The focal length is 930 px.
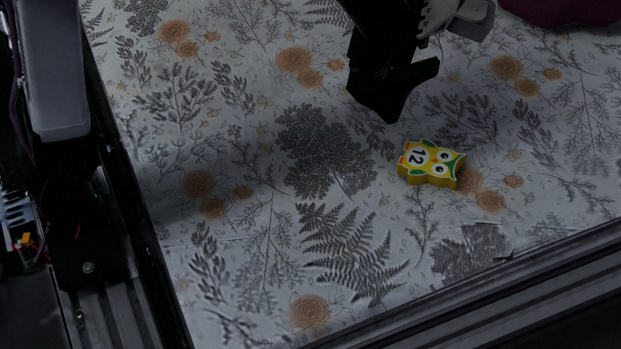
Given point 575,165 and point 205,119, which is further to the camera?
point 205,119

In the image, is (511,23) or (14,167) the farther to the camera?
(511,23)

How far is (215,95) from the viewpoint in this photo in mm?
1161

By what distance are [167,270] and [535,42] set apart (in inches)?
21.33

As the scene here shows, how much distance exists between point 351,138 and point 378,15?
21.0cm

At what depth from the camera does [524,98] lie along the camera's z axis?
1.121 metres

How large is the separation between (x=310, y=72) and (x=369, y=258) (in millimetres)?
287

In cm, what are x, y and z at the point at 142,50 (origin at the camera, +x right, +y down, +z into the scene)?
(-22.0, -16.3, 122.0)

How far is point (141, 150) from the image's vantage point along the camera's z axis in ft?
3.661

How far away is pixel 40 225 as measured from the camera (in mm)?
1058

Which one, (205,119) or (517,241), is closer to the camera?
(517,241)

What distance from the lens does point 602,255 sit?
1016 millimetres

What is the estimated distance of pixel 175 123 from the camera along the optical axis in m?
1.139

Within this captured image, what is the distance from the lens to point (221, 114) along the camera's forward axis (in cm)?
114.2

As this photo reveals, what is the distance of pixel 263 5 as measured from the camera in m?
1.256

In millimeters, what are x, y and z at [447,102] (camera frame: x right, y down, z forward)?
(166, -88, 1126)

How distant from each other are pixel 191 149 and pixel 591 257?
0.474 meters
